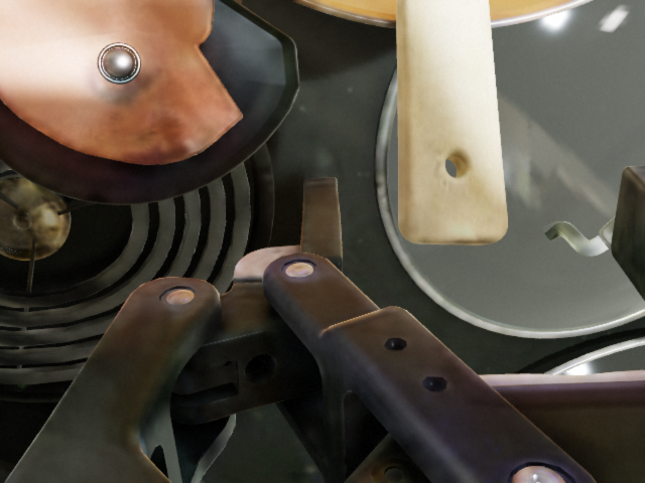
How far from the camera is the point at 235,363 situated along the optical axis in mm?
120

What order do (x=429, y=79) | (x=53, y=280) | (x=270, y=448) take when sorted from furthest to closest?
(x=270, y=448) → (x=53, y=280) → (x=429, y=79)

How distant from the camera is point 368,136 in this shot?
37.6 cm

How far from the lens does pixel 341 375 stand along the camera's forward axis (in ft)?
0.325

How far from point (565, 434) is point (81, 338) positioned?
12.83 inches

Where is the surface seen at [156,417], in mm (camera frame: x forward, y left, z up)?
(98, 21, -23)

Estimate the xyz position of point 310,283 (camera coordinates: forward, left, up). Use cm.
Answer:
(11.7, 0.2, -0.6)

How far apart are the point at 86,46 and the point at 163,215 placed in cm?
19.0

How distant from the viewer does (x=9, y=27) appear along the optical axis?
0.542 ft

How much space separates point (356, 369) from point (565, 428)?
26 mm

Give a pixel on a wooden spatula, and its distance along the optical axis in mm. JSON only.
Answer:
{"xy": [427, 36], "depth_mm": 189}

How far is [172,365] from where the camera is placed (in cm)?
10.4

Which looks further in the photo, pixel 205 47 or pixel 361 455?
pixel 205 47

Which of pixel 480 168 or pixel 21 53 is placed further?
pixel 480 168

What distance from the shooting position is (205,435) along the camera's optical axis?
0.122 metres

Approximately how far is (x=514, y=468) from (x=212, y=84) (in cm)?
12.5

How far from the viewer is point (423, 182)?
18.3 centimetres

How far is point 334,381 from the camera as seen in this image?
10.2 cm
